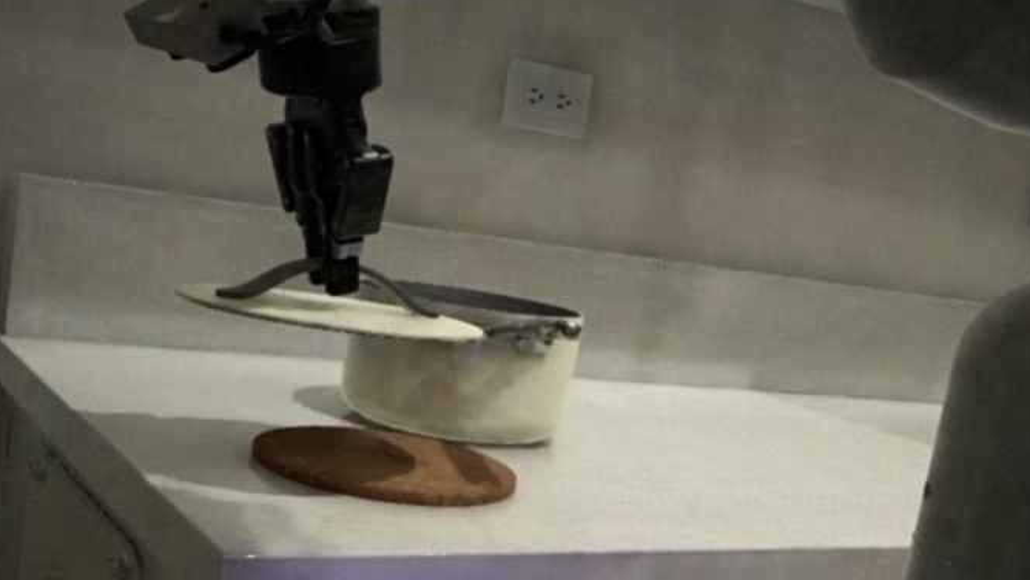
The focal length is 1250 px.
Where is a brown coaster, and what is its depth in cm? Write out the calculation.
Location: (397, 480)
Opposite edges: (253, 446), (516, 486)
Apparent size = sqrt((516 - 253)^2 + (486 - 446)^2) = 266 px
Physical size: about 17.7 cm
Depth = focal length * physical size / apparent size = 1250 * 17.7 / 266 = 83.2 cm
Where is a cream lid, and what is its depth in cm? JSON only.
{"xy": [299, 306], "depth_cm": 78.4}
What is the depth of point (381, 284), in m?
0.827
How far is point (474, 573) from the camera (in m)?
0.701
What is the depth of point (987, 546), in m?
0.396
